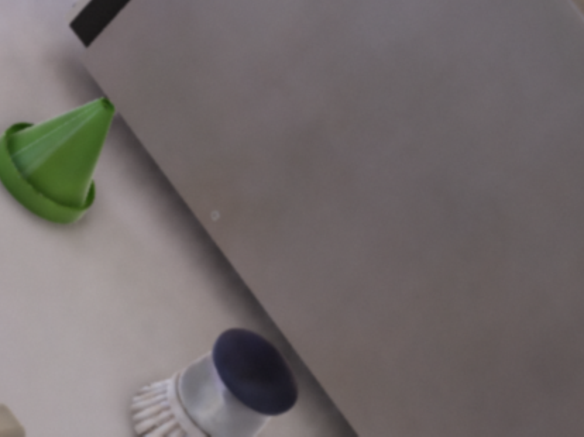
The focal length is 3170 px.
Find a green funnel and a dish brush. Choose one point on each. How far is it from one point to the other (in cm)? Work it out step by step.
Green funnel: at (27, 167), depth ≈ 184.2 cm
Dish brush: at (257, 391), depth ≈ 173.4 cm
Difference across the image ≈ 17.8 cm
Depth difference = 184.2 − 173.4 = 10.8 cm
Straight-line distance = √(difference across the image² + depth difference²) = √(17.8² + 10.8²) = 20.8 cm
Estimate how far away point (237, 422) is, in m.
1.746
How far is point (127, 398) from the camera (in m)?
1.782
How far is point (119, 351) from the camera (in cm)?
180.7
